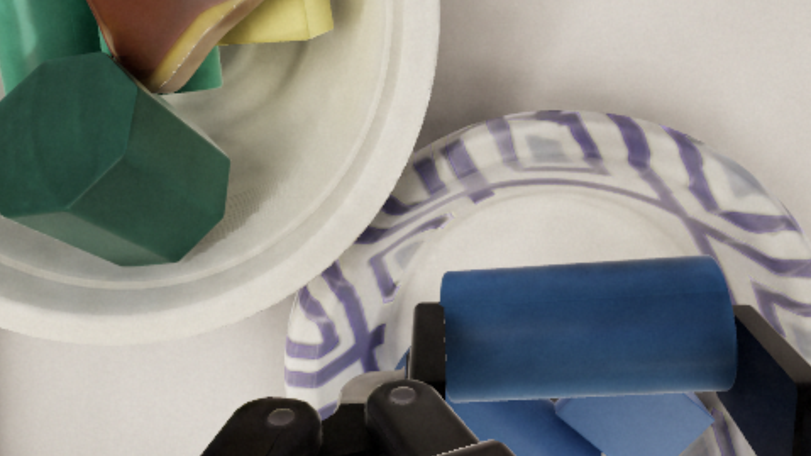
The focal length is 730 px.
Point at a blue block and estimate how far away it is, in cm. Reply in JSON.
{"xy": [639, 353], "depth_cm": 14.8}
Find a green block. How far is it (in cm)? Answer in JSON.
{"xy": [92, 129], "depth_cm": 15.3}
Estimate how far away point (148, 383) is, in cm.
23.7
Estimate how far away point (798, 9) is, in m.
0.211
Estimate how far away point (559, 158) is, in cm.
18.5
